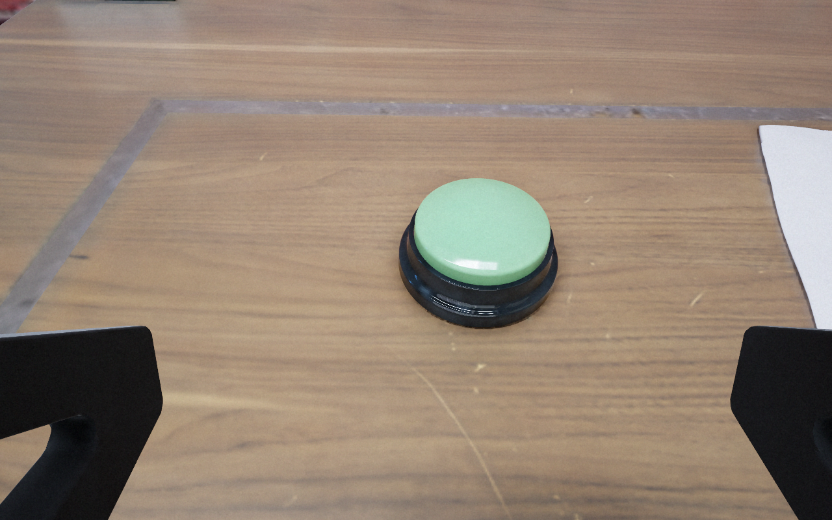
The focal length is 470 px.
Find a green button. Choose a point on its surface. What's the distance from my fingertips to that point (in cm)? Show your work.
Where the fingertips would meet: at (447, 366), depth ≈ 7.3 cm
Green button: at (477, 223), depth ≈ 23.2 cm
Ahead = object depth − fingertip depth = 23.2 − 7.3 = 15.9 cm
Right of the fingertips ≈ 2.6 cm
Down from the fingertips ≈ -3.5 cm
Distance = √(ahead² + right² + down²) = √(15.9² + 2.6² + (-3.5)²) = 16.5 cm
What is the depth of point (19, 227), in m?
0.289
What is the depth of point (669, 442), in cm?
20.6
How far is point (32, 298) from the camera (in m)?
0.255
